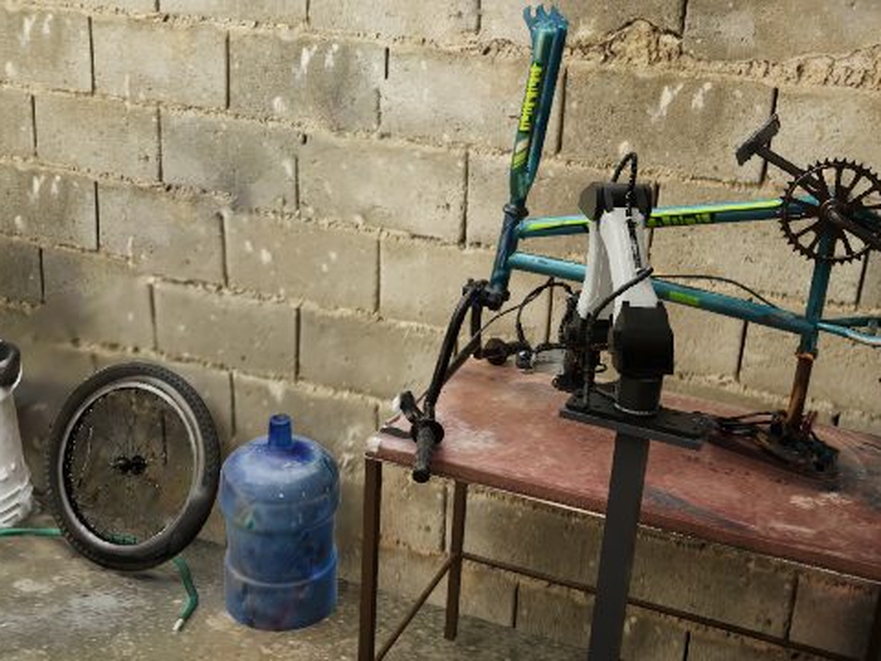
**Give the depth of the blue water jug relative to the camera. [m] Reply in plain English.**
Looks like 2.44 m.

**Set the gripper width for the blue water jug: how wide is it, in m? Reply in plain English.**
0.26 m or so.

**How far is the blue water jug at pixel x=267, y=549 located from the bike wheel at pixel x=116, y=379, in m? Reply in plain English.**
Close to 0.68 m.

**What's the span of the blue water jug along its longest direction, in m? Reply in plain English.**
I make the blue water jug about 0.53 m.

